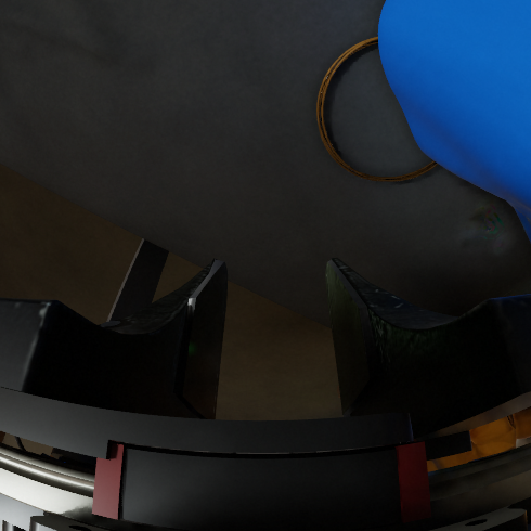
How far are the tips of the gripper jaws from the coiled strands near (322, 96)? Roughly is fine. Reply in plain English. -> From the end effector fingertips to the coiled strands near (322, 96) it is 0.15 m.
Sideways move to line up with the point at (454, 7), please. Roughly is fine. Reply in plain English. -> Seen from the wrist camera, the point at (454, 7) is offset from the fingertips by 0.10 m to the right.
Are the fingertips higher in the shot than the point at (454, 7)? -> No.
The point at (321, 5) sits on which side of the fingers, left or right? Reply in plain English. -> Compared with the jaws, the point at (321, 5) is off to the right.
